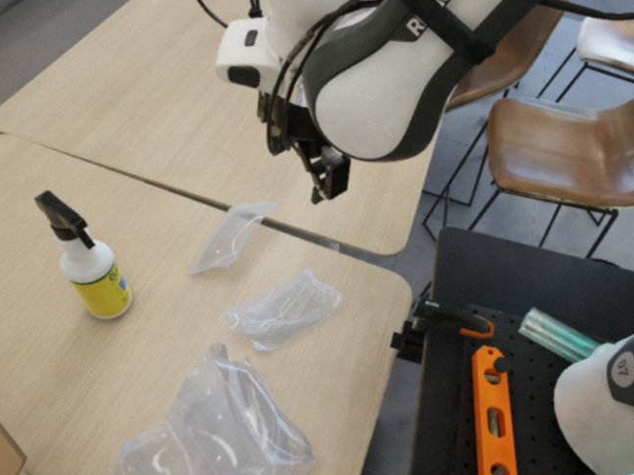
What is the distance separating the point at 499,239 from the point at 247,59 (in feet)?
1.635

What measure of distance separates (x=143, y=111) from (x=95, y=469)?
73.1cm

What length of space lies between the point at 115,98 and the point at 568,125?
1.377 m

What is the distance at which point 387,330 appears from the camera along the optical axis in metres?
0.757

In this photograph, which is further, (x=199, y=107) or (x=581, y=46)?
(x=581, y=46)

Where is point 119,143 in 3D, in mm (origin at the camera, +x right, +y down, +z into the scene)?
(-410, -194, 965)

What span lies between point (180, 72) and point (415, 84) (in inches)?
38.88

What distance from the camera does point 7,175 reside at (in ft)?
2.920

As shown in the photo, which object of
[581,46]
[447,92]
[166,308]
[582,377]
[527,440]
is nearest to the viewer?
[447,92]

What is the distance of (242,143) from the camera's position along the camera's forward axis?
0.996m

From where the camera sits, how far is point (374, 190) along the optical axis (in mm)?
947

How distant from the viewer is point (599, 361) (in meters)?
0.490

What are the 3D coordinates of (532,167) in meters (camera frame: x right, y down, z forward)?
(0.648, -0.209, 1.386)

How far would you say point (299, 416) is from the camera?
2.174 feet

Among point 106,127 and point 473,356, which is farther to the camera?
point 106,127

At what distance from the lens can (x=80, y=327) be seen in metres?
0.718

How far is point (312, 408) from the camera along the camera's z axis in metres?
0.671

